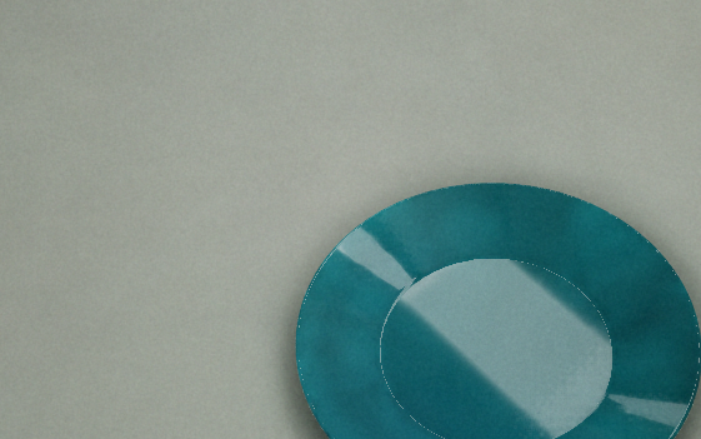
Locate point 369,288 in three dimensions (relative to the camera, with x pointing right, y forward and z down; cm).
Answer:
(0.5, 35.7, 1.8)

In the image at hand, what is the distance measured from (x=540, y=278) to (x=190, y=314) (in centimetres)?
9.2

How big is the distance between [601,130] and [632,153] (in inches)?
0.47

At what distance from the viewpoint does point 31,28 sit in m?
0.439

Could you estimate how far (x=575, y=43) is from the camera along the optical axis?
0.419 m

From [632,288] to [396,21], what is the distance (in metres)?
0.126

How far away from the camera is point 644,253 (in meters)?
0.354

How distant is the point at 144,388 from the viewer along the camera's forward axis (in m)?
0.348

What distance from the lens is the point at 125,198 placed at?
390mm

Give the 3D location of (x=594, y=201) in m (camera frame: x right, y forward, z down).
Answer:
(0.066, 0.378, -0.005)

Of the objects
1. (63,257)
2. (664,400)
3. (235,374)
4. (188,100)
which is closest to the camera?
(664,400)

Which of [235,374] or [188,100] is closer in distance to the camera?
[235,374]

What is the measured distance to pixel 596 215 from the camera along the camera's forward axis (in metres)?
0.363

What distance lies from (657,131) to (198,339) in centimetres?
14.3

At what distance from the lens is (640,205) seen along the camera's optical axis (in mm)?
376

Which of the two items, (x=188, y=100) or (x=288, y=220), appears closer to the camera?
(x=288, y=220)

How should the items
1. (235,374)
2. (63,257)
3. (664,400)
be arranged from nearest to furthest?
(664,400) < (235,374) < (63,257)

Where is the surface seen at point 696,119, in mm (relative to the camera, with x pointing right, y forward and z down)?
(99, 395, -29)

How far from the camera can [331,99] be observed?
0.410 metres

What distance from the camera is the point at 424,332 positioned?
350 millimetres

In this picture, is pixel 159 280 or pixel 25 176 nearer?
pixel 159 280

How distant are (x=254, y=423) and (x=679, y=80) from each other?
16.4cm

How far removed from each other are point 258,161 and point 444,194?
0.058 metres
